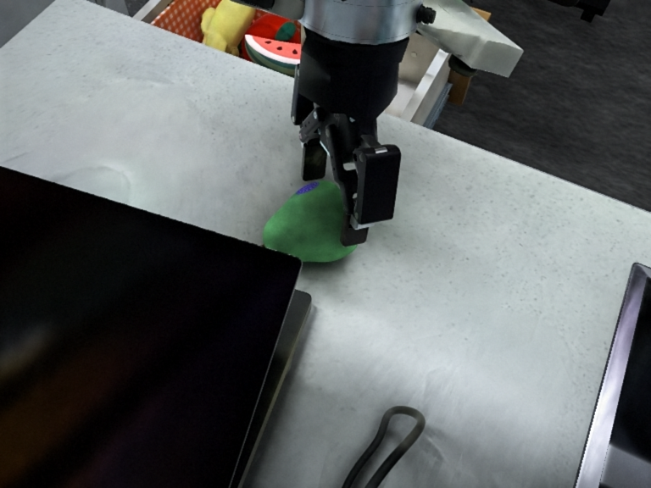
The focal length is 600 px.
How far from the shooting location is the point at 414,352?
19.00 inches

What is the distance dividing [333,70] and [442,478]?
0.30m

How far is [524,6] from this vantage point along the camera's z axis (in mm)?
2058

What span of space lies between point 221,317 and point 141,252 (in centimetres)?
7.4

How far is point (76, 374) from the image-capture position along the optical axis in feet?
1.32

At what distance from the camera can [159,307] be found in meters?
0.41

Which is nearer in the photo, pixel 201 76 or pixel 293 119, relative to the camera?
pixel 293 119

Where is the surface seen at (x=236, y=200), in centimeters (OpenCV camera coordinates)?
(-8.2, -4.1, 55.6)

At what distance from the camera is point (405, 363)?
478 millimetres

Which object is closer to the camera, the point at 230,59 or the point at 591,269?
the point at 591,269

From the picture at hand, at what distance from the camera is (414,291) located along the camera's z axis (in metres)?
0.51

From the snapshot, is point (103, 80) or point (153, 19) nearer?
point (103, 80)

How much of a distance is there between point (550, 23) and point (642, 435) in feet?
6.16

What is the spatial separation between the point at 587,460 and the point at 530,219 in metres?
0.21

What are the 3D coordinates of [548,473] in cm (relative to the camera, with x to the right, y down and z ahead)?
(16.3, 16.7, 43.7)

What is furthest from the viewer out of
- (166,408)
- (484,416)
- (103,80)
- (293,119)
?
(103,80)

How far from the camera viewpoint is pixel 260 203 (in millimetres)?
554

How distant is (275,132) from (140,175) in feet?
0.45

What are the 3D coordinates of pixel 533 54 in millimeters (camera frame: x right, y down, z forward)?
(674, -613, 1935)

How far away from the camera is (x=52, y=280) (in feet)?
1.37

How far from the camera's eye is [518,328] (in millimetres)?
495

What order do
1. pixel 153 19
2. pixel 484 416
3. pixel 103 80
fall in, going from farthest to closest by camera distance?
1. pixel 153 19
2. pixel 103 80
3. pixel 484 416

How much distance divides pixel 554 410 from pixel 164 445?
0.29 metres
